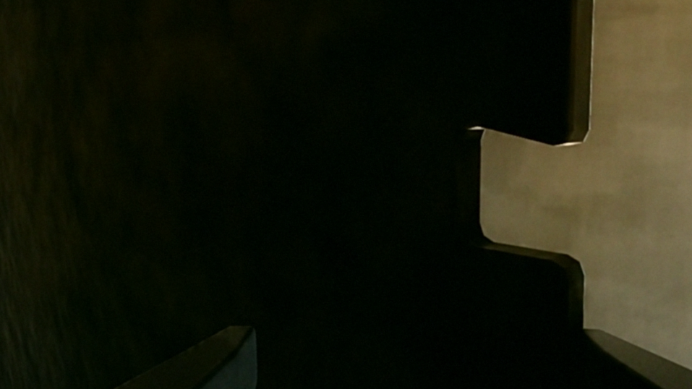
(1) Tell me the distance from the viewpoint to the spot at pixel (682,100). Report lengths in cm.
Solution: ~15.6 cm
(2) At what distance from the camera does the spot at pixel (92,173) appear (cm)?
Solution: ~22.3 cm
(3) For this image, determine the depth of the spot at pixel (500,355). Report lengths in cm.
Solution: ~10.7 cm
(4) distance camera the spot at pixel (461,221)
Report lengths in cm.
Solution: ~11.2 cm
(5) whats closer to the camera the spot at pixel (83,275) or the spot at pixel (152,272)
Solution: The spot at pixel (152,272)
